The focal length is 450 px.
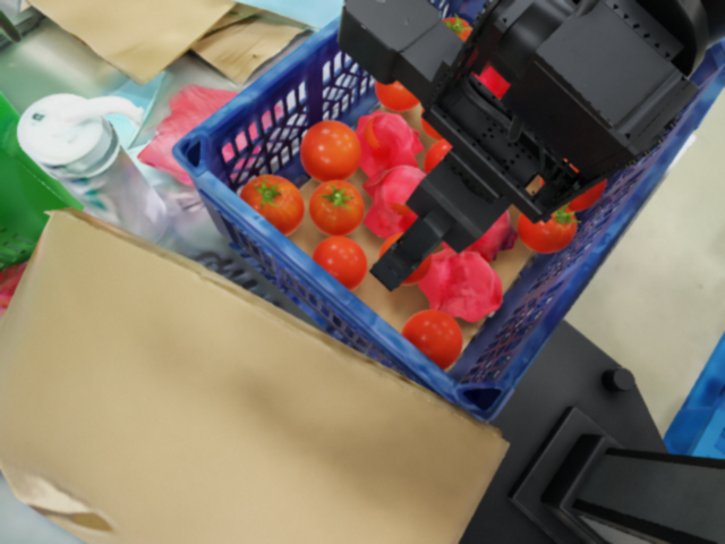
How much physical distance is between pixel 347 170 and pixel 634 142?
1.143ft

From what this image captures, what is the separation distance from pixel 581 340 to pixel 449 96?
96.5cm

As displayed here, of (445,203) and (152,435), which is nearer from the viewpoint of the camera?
(445,203)

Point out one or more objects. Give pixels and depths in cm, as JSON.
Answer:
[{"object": "tomato", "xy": [321, 145], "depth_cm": 49.1}, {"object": "blue crate", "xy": [202, 152], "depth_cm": 37.9}]

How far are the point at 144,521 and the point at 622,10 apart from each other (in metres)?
0.510

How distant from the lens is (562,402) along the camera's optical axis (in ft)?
3.353

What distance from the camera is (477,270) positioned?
0.469m

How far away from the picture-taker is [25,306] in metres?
0.405

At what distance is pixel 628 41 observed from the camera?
189mm

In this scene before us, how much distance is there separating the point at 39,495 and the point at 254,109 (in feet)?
1.374

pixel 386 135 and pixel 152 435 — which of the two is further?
pixel 386 135

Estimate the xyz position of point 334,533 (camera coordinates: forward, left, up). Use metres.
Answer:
(0.376, 0.023, -0.220)

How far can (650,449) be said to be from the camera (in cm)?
100.5

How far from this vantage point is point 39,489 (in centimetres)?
42.4

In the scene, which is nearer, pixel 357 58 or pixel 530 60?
pixel 530 60

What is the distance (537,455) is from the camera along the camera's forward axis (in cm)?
96.6

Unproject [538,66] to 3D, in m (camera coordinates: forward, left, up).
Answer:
(0.193, -0.076, 0.089)

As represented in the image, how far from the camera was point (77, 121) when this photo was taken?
361 millimetres
